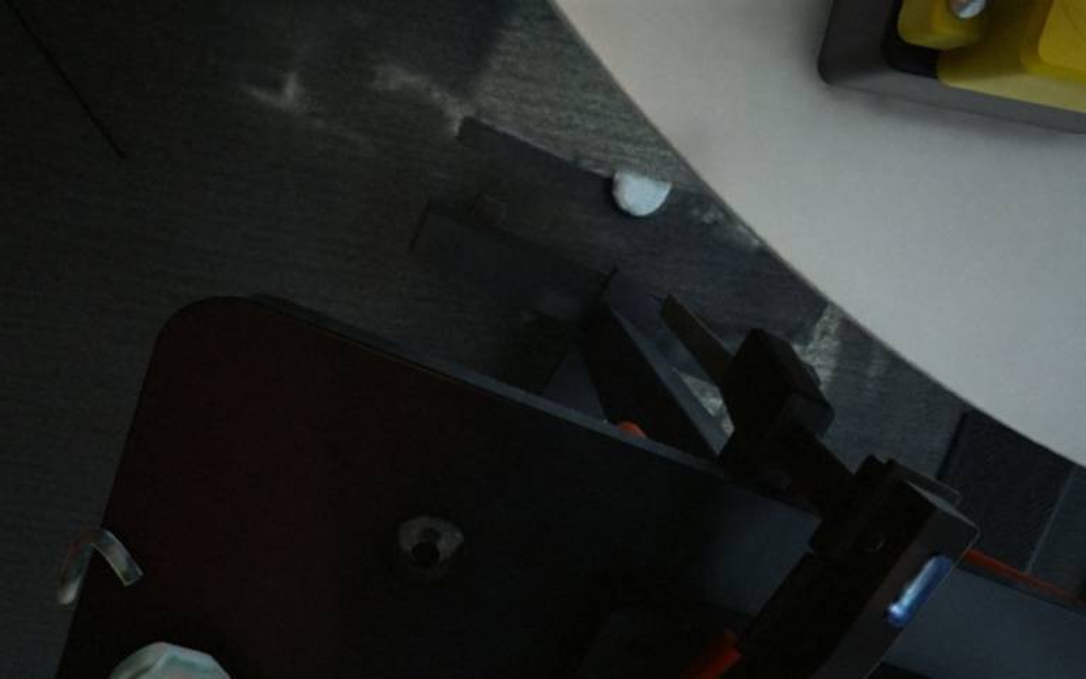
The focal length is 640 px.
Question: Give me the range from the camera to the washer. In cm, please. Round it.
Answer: ~20 cm

